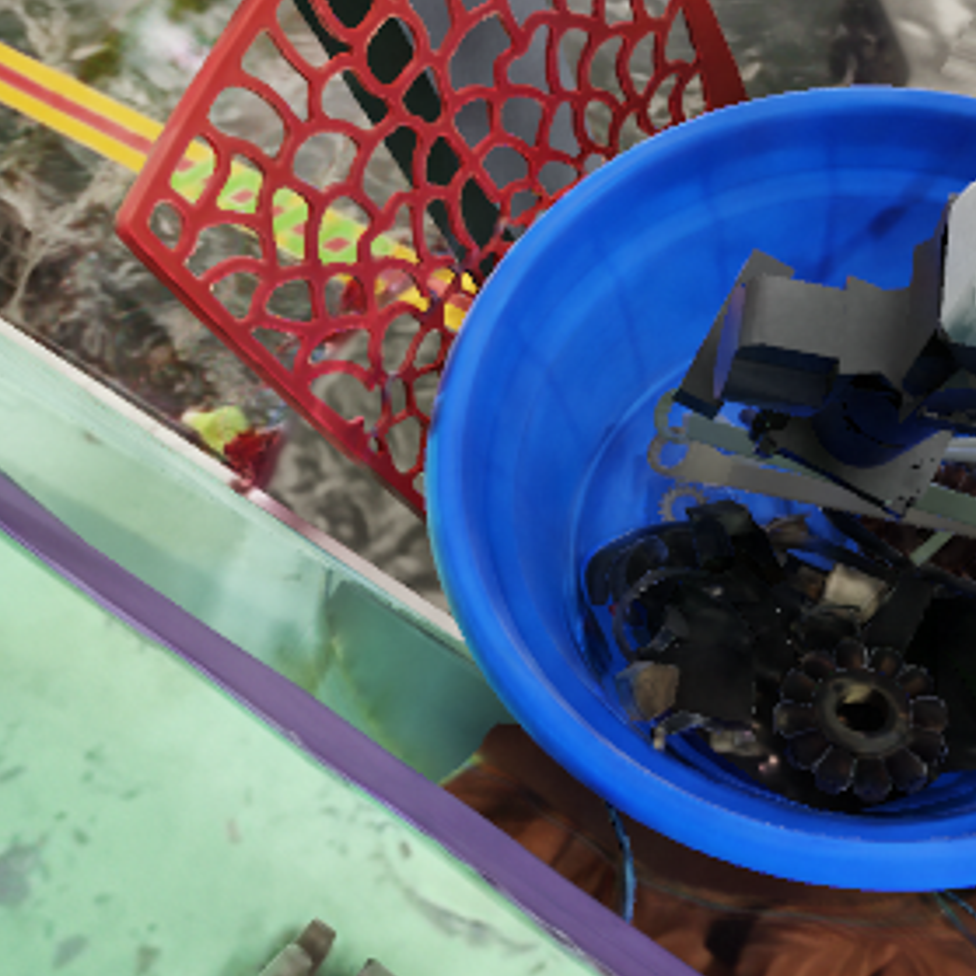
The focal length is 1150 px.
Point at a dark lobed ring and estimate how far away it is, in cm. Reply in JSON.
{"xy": [816, 687], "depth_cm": 69.4}
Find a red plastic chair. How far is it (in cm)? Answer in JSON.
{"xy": [215, 320], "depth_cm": 70.1}
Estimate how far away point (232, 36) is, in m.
0.671
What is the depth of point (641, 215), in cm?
76.9
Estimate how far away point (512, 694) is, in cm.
60.1
